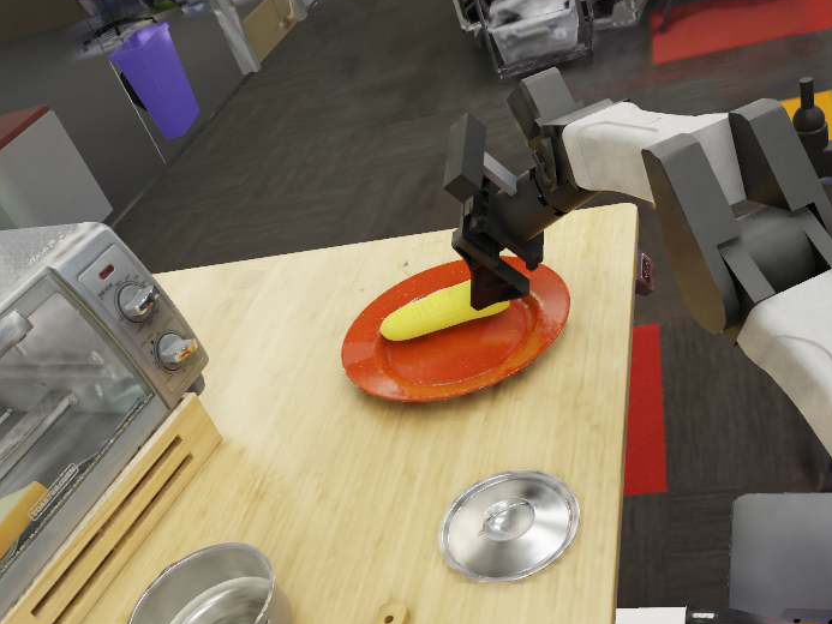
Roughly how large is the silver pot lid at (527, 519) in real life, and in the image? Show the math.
Real size: about 12.1 cm
Opposite edges: (439, 549), (578, 502)
Size in the image = sqrt((578 - 439)^2 + (549 - 502)^2) = 147 px
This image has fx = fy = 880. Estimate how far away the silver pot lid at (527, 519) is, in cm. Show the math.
Depth = focal length * real size / size in the image = 880 * 12.1 / 147 = 72.4 cm
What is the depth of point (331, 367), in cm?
98.6
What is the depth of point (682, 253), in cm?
56.0
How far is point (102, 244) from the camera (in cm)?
82.4
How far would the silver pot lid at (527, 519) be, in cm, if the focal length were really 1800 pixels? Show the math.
Depth = focal length * real size / size in the image = 1800 * 12.1 / 147 = 148.2 cm
